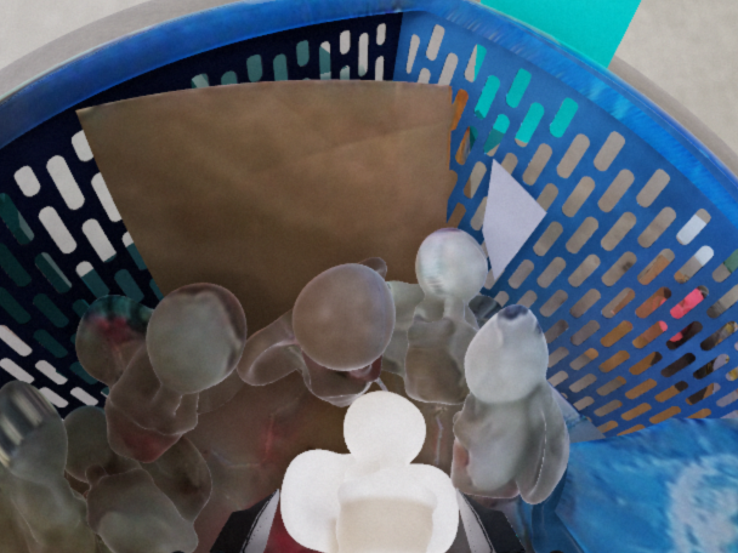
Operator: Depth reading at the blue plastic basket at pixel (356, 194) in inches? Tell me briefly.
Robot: Roughly 7.4 inches.
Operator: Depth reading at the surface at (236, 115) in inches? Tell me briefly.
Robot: Roughly 5.1 inches.
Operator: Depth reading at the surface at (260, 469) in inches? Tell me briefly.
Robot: Roughly 7.8 inches.
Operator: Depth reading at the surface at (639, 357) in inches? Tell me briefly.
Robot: Roughly 7.4 inches.
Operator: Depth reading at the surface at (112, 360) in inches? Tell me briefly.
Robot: Roughly 6.6 inches.
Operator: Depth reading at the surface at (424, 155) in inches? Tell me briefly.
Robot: Roughly 8.3 inches.
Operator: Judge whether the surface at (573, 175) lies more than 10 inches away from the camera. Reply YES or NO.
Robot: NO
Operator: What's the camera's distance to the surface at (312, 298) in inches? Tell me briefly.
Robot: Looks like 5.7 inches.
